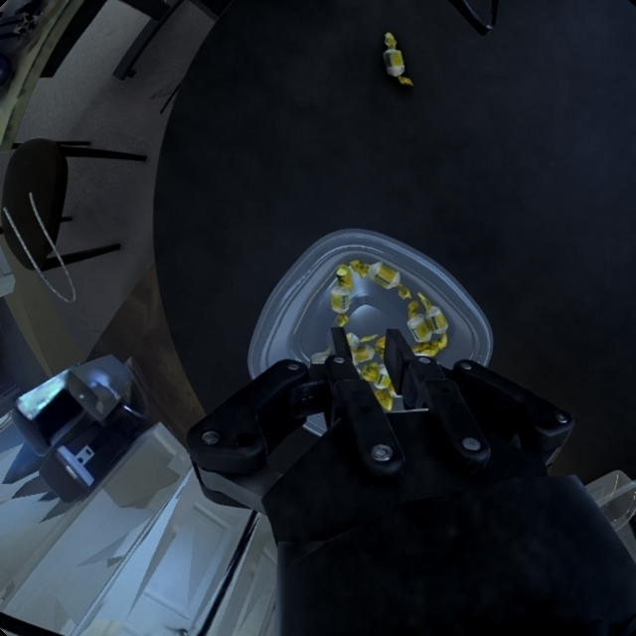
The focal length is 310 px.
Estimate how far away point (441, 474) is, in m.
0.068
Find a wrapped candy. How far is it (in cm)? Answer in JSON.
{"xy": [395, 57], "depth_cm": 17.6}
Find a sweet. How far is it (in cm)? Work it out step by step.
Pixel: (342, 295)
Endpoints: (337, 323), (344, 264)
Size in the image = √((344 − 337)² + (323 − 264)²) = 59 px
Actual size ≈ 5.1 cm
Distance from the camera = focal length × actual size / size in the image = 310 × 5.1 / 59 = 26.8 cm
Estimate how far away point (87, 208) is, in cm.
111.0
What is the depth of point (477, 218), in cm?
22.4
